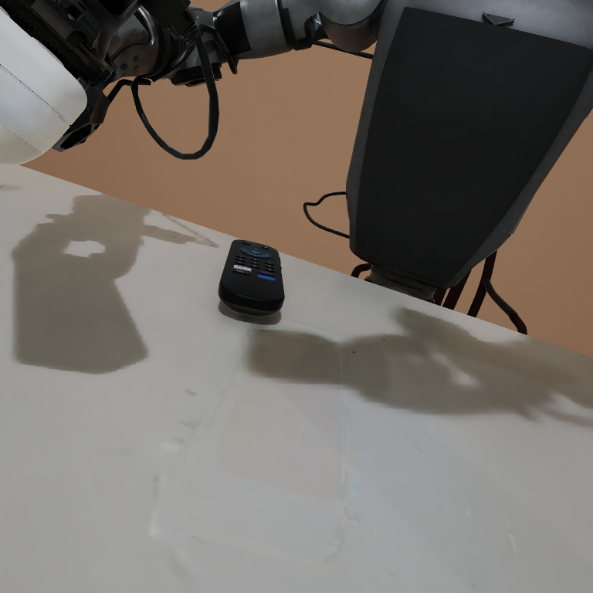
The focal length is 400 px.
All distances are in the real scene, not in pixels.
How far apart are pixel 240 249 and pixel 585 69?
0.32 metres

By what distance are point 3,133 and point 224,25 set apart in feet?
1.42

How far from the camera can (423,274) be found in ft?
1.48

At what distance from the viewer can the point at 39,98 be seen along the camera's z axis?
8.6cm

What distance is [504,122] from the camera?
35.0 cm

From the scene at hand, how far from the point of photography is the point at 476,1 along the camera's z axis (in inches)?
13.34

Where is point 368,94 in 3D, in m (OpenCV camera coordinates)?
(0.073, -0.204, 0.407)

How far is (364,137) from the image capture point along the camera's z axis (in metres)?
0.42

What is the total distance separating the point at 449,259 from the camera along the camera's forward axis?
0.43 metres

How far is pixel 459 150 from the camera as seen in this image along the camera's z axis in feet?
1.23

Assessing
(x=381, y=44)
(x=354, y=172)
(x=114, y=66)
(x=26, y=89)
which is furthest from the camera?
(x=354, y=172)

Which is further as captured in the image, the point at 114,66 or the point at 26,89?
the point at 114,66

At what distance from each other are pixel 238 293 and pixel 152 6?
16.7 centimetres

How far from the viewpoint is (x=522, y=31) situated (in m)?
0.33

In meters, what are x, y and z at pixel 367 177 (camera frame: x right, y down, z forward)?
(0.076, -0.127, 0.428)

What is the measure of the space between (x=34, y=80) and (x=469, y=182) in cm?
37.8

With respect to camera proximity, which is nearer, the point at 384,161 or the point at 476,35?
the point at 476,35

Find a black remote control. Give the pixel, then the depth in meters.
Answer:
(246, 272), 0.275 meters
